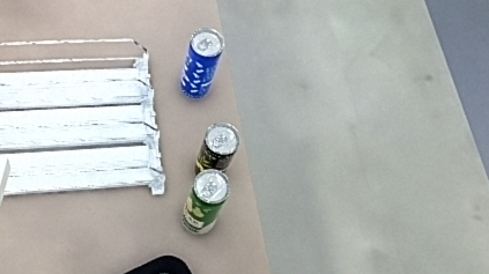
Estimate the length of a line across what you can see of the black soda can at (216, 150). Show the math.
Real span ~ 5.1 cm
Edges: (201, 145), (233, 157)
Span in pixels = sqrt((233 - 201)**2 + (157 - 145)**2) = 34 px
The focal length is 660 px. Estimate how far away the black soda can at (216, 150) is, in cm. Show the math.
Depth = focal length * real span / span in pixels = 660 * 5.1 / 34 = 99.0 cm
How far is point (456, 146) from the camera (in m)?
2.28
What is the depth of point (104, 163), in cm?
104.6
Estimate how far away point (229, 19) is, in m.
2.37
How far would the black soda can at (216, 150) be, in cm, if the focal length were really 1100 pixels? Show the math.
Depth = focal length * real span / span in pixels = 1100 * 5.1 / 34 = 165.0 cm
